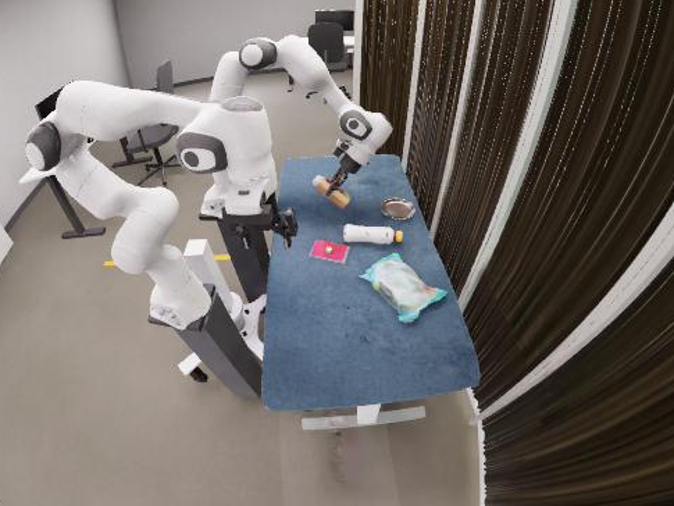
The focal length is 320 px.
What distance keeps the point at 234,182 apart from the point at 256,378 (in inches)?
44.34

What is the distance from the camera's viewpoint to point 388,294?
3.111ft

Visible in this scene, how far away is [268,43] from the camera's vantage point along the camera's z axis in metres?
0.792

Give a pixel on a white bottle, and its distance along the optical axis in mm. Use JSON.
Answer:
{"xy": [357, 232], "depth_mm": 1093}

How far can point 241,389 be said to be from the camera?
1355 millimetres

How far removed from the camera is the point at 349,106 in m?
1.019

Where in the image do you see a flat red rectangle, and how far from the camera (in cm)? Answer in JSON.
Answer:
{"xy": [339, 255], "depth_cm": 108.7}

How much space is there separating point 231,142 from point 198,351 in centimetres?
86.1

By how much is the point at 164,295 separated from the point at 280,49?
808 millimetres

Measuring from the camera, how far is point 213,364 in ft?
3.752

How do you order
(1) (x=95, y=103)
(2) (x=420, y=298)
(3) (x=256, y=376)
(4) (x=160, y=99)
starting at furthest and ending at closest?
(3) (x=256, y=376) > (2) (x=420, y=298) > (4) (x=160, y=99) > (1) (x=95, y=103)

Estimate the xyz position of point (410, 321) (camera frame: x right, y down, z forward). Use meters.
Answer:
(0.211, 0.201, 0.885)

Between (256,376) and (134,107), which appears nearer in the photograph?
(134,107)

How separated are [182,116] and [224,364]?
0.912 metres

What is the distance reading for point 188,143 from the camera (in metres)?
0.471

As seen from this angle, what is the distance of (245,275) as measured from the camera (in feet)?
4.998

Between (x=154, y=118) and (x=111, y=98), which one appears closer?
(x=111, y=98)

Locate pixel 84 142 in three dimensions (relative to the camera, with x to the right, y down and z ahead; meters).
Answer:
(-0.604, -0.245, 0.549)

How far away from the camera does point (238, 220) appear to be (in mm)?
552
